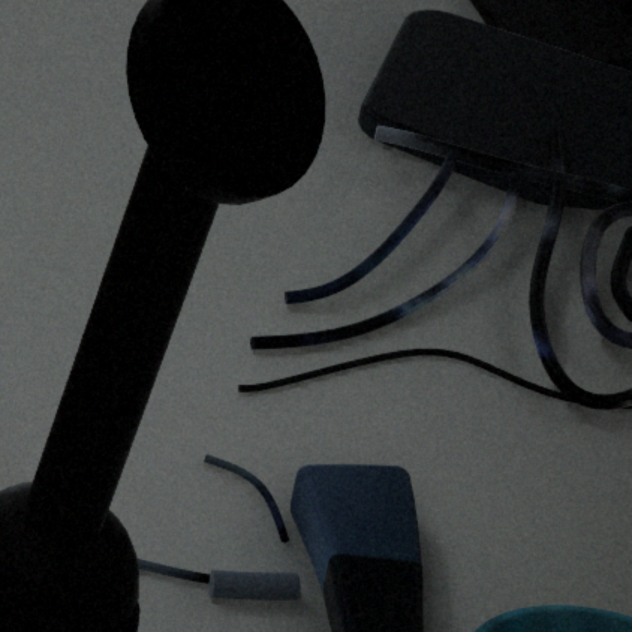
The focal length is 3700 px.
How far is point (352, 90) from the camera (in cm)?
149.3
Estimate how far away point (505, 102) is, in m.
1.479
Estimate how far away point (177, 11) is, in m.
0.494
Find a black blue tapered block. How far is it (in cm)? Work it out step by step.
Pixel: (370, 565)
Edge pixels: (305, 548), (420, 548)
Size in the image = 420 - 305 = 115 px
Actual size ≈ 3.8 cm
Distance from the camera = focal length * actual size / size in the image = 3700 * 3.8 / 115 = 122.3 cm
